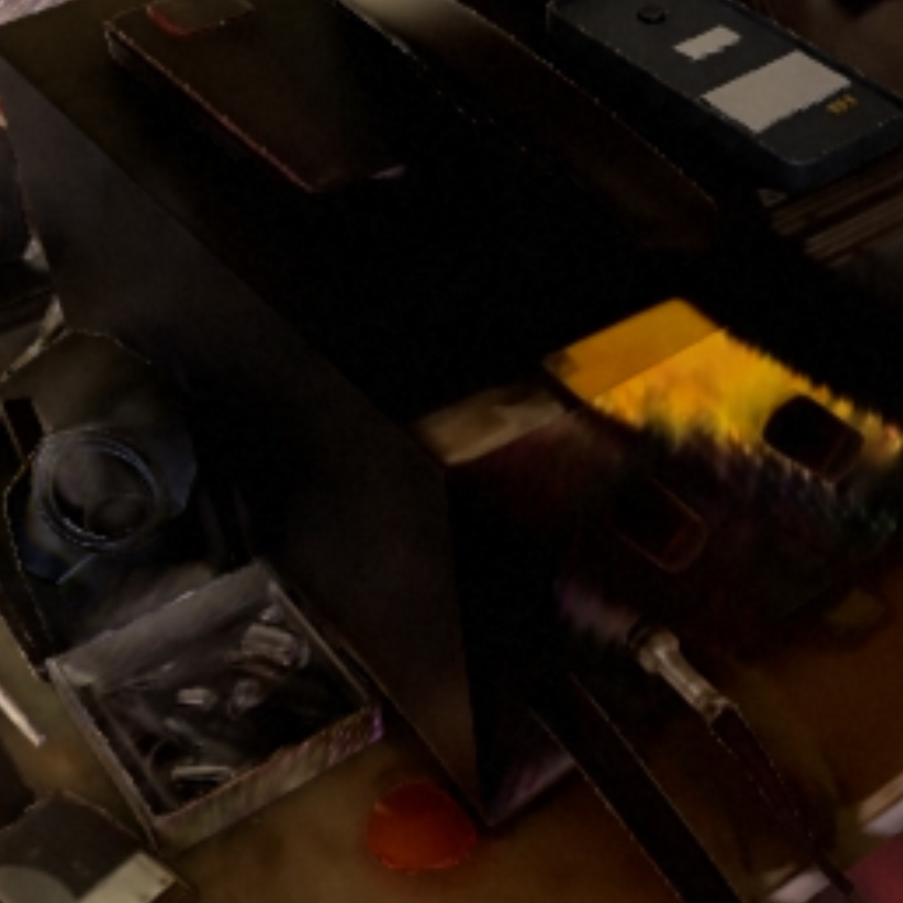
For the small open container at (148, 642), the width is seventy-three millimetres.
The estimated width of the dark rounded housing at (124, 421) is fifty-eight millimetres.
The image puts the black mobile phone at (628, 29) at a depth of five hundred fifty-five millimetres.
